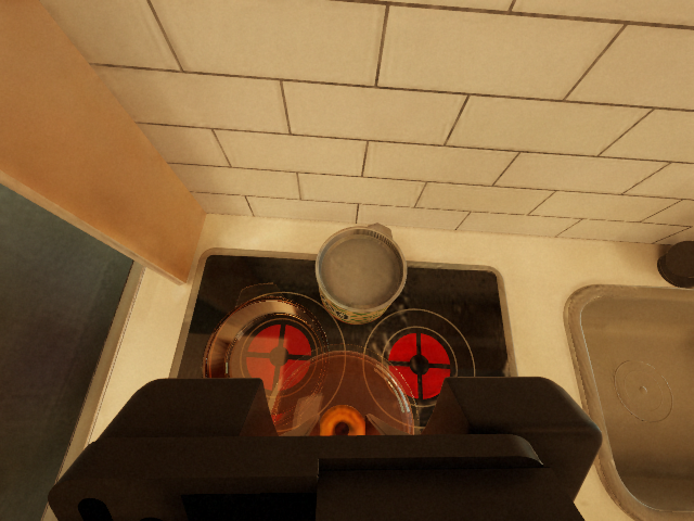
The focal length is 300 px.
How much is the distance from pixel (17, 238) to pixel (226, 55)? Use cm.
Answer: Around 32.2 centimetres.
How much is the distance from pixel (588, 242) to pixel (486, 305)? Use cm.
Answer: Around 13.4 centimetres.
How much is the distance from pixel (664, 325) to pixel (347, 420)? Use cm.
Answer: Around 39.3 centimetres.
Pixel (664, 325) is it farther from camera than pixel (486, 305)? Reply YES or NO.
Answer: YES.
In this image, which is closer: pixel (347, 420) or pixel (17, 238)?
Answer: Pixel (347, 420).
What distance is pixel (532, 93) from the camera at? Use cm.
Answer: Around 15.3 centimetres.
